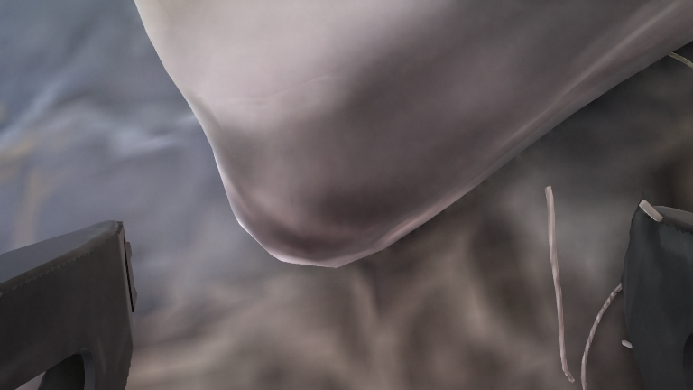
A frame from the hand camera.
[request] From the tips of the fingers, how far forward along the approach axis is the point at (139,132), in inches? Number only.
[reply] 2.1
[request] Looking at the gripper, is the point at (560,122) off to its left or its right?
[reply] right
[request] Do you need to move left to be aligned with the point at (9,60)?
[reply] yes
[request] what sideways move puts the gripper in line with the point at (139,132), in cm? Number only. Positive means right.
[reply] -4.4
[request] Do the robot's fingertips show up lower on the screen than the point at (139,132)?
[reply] yes
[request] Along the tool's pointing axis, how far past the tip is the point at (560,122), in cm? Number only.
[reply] 2.6
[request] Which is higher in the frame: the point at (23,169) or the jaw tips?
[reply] the point at (23,169)
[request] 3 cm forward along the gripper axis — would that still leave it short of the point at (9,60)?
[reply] yes
